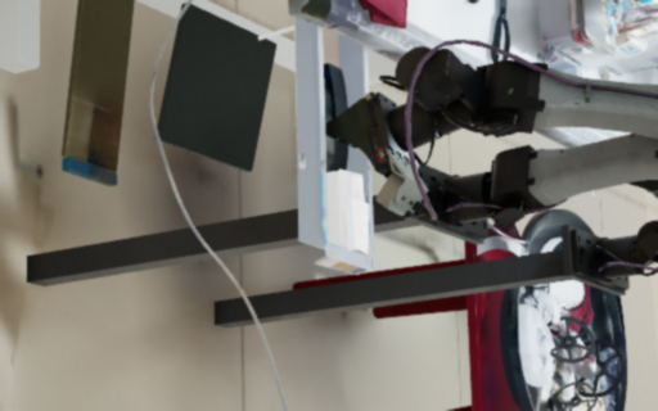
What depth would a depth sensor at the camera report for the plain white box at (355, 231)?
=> 2.38 metres
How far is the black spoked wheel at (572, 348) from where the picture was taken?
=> 3.25 metres
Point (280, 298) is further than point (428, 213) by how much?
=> 0.93 metres
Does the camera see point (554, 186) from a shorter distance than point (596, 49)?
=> yes
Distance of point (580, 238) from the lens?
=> 2.87 metres
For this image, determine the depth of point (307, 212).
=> 2.35 metres
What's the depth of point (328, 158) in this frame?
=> 2.41 metres
